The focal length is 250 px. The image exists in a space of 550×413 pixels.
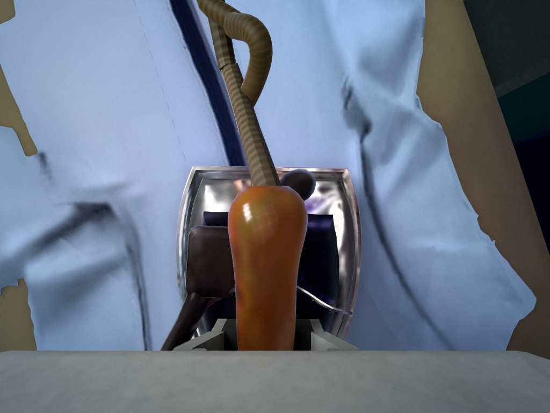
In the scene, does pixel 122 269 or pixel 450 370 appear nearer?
pixel 450 370

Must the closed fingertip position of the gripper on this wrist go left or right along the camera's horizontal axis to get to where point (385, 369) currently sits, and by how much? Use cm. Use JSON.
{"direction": "right", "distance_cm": 3.8}

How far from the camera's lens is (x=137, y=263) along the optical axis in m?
0.234

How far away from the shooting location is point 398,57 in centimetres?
24.4

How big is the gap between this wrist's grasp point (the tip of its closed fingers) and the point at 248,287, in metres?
0.053

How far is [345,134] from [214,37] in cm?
14.2

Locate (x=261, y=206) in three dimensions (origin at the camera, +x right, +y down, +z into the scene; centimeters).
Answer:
(-0.5, 0.0, 9.3)

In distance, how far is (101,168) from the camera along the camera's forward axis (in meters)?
0.240

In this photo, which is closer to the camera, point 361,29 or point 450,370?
point 450,370

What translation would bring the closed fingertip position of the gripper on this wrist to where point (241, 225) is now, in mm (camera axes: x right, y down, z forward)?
(-9, -62, -45)

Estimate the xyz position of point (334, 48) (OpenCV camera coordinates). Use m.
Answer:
(0.058, -0.155, 0.246)

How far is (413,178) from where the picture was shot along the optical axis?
0.804 ft

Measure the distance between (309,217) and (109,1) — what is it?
0.936ft

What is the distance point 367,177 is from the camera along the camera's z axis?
0.242 meters

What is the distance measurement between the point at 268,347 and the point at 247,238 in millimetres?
49

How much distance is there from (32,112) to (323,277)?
0.307 m

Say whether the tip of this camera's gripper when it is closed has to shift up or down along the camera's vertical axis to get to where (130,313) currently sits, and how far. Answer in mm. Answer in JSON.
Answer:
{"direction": "down", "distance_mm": 32}

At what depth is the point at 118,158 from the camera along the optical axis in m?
0.241

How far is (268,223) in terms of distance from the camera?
0.093 meters

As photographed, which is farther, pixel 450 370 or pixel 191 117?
pixel 191 117

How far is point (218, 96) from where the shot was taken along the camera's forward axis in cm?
24.6

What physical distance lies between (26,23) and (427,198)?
424mm

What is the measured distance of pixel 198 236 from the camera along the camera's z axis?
150mm

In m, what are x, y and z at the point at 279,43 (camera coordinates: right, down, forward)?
(0.004, -0.161, 0.248)

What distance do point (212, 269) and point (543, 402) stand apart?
0.450ft
